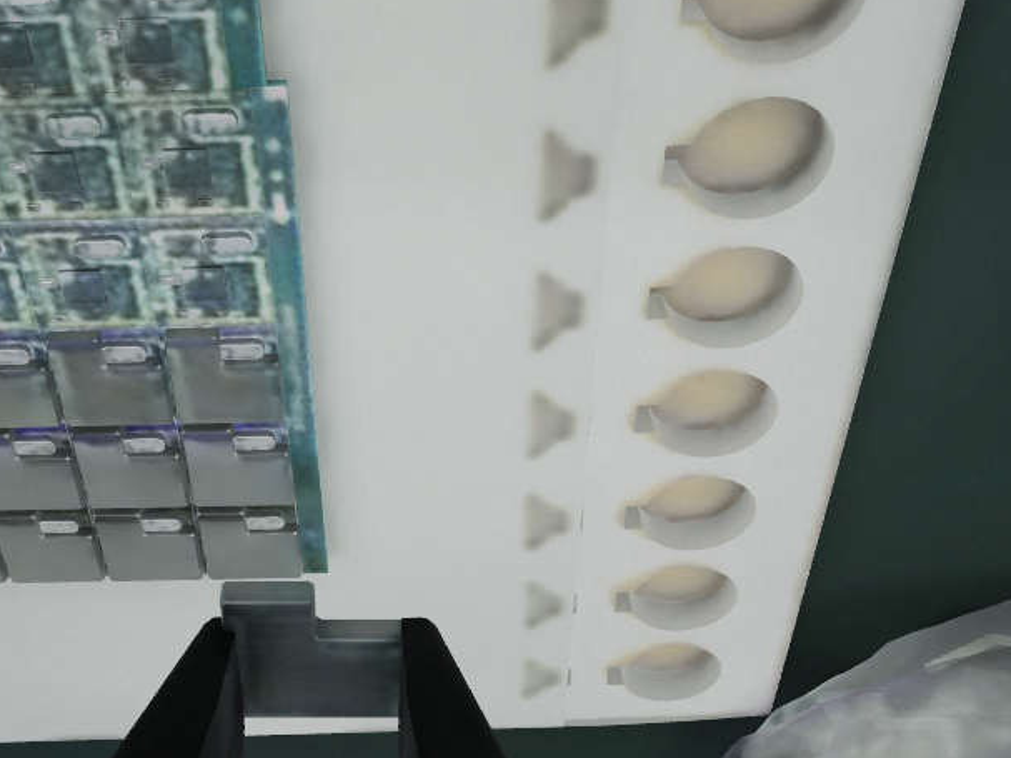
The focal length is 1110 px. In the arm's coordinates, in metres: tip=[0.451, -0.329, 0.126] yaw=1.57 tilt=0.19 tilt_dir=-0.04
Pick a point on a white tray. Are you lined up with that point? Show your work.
White tray: pixel (727, 202)
Spot straight below the gripper: (337, 228)
Error right in the picture ≈ 0.062 m
Error up in the picture ≈ 0.001 m
Picture right, in the arm's axes = (cos(yaw), sin(yaw)) = (cos(1.57), sin(1.57)) = (0.001, 1.000)
Picture up, in the arm's axes = (-sin(yaw), cos(yaw)) = (-1.000, 0.001)
Move = error right * picture right + error up * picture up = 0.062 * (0.001, 1.000) + 0.001 * (-1.000, 0.001) = (-0.001, 0.062) m
Target = tip + move = (0.451, -0.329) + (-0.001, 0.062) = (0.450, -0.267) m
Length of the move = sqrt((-0.001)^2 + 0.062^2) = 0.062 m
Lined up (within 0.02 m)? 0.062 >= 0.02, so no
